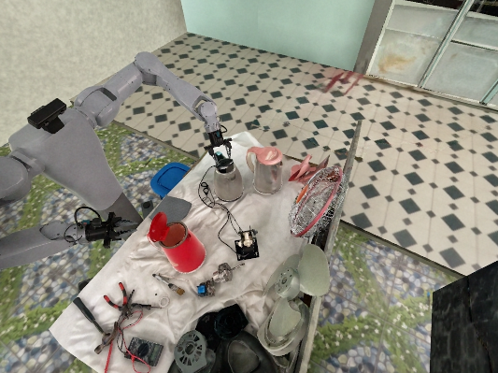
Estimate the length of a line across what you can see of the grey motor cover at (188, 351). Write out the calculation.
Physical span ≈ 13.2 cm
Edge pixels: (173, 353), (207, 349)
Span in the image = √((207 - 173)² + (353 - 349)²) = 34 px
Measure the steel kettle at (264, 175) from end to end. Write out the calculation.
Physical span ≈ 27.7 cm
Edge pixels: (264, 146), (264, 194)
Span in the image = 194 - 146 = 48 px
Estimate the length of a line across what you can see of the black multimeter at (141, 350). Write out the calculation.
Physical span ≈ 13.1 cm
Edge pixels: (128, 346), (159, 356)
Span in the image = √((159 - 128)² + (356 - 346)²) = 33 px
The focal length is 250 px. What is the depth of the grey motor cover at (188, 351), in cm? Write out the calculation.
Depth = focal length · physical span / span in the image = 250 · 13.2 / 34 = 97.1 cm
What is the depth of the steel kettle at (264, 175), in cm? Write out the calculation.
Depth = focal length · physical span / span in the image = 250 · 27.7 / 48 = 144.3 cm
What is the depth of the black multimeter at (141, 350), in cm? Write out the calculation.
Depth = focal length · physical span / span in the image = 250 · 13.1 / 33 = 99.2 cm
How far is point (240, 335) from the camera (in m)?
0.984
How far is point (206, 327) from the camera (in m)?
0.996
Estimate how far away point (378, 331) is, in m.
1.582
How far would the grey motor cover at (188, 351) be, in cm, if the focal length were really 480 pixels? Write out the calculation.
Depth = focal length · physical span / span in the image = 480 · 13.2 / 34 = 186.4 cm
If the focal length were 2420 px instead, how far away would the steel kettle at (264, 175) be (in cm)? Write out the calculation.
Depth = focal length · physical span / span in the image = 2420 · 27.7 / 48 = 1396.5 cm
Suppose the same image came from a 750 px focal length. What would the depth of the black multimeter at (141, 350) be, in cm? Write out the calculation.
Depth = focal length · physical span / span in the image = 750 · 13.1 / 33 = 297.7 cm
